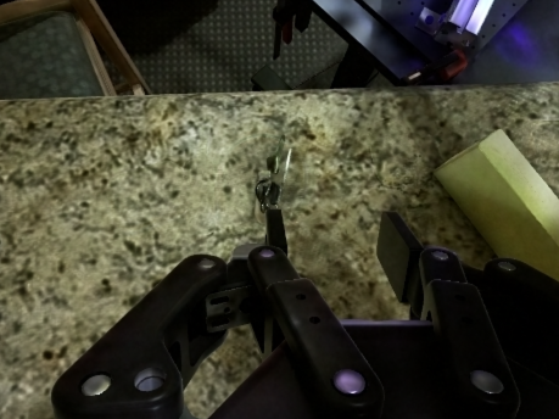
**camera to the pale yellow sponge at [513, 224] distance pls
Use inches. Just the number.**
11.0

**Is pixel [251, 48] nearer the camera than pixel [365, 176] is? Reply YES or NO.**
NO

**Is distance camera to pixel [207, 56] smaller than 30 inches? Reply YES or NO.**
NO

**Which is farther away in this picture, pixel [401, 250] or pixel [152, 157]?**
pixel [152, 157]

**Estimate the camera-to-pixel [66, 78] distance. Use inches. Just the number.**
26.5

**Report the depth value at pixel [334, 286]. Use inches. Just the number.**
12.2

